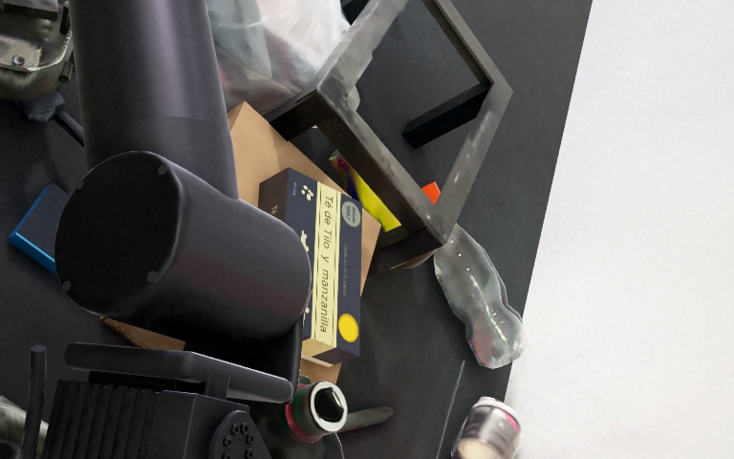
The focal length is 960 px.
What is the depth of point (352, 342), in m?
0.832
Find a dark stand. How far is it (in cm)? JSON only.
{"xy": [391, 185], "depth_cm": 91.5}
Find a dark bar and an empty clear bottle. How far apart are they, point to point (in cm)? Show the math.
Dark bar: pixel (377, 417), depth ≈ 98.4 cm
Empty clear bottle: pixel (496, 327), depth ≈ 111.6 cm
Offset across the image ≈ 16.0 cm
Depth offset = 111.6 - 98.4 = 13.2 cm
Straight-line distance = √(offset across the image² + depth offset²) = √(16.0² + 13.2²) = 20.7 cm
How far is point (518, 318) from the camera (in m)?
1.133
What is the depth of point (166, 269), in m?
0.418
